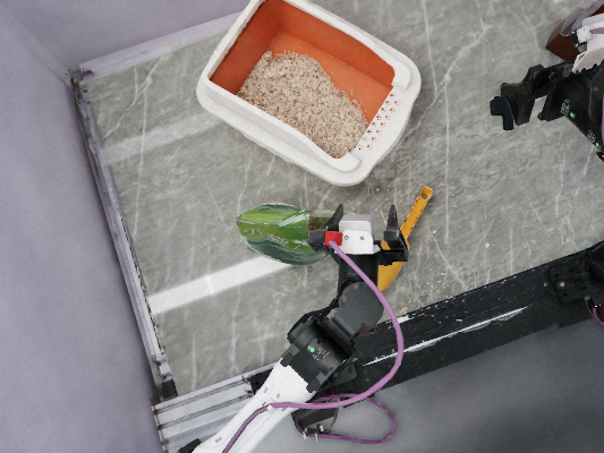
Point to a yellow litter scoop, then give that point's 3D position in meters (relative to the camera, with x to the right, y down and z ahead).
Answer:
(408,223), at (0.216, -0.006, 1.230)

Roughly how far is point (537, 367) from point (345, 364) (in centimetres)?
52.8

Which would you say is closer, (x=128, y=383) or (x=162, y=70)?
(x=128, y=383)

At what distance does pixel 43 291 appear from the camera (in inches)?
35.68

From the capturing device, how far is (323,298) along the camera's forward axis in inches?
48.05

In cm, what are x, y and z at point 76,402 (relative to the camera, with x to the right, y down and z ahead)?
(-32.6, 25.5, 89.2)

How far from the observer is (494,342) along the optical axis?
1170mm

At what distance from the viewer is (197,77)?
1332 millimetres

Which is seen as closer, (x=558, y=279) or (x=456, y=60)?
(x=558, y=279)

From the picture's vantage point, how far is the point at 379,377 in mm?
1178

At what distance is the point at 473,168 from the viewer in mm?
1241

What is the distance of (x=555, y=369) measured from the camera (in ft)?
3.775

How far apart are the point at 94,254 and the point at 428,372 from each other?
26.95 inches

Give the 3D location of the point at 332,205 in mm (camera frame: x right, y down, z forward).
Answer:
(63, -43, 1253)

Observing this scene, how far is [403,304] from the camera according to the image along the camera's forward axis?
120.4 cm

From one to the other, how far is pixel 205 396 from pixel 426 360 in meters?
0.439

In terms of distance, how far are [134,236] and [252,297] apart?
281mm
